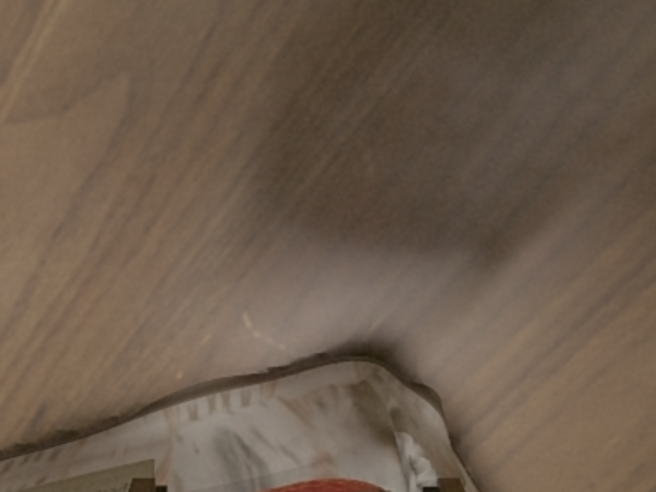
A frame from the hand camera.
> Do you think the point at (83, 271) or the point at (345, 84) is closer to the camera?
the point at (345, 84)
> Where along the depth axis is the point at (389, 98), counting from the camera?
17.5 centimetres
> how far the point at (345, 84) from the point at (389, 98)
1.1 centimetres
